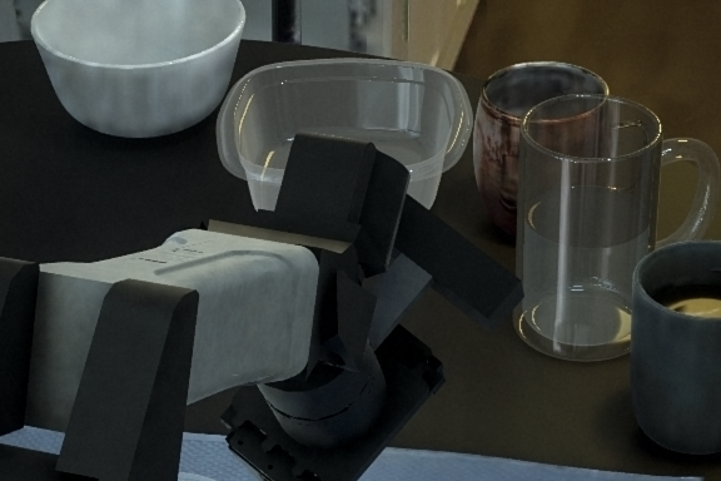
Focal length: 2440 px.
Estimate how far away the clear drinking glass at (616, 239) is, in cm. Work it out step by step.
Physical size: about 16.5 cm
Edge pixels: (612, 357), (622, 97)
Apparent size = sqrt((622 - 612)^2 + (357 - 97)^2) = 260 px
Distance = focal length * physical size / apparent size = 2440 * 16.5 / 260 = 154.8 cm
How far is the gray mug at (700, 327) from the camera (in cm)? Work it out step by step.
Physical size: about 13.0 cm
Edge pixels: (700, 240), (700, 454)
Apparent size = 454 - 240 = 214 px
Distance = focal length * physical size / apparent size = 2440 * 13.0 / 214 = 148.2 cm
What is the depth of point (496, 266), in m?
1.180
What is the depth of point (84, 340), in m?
0.861
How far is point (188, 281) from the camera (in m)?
0.904
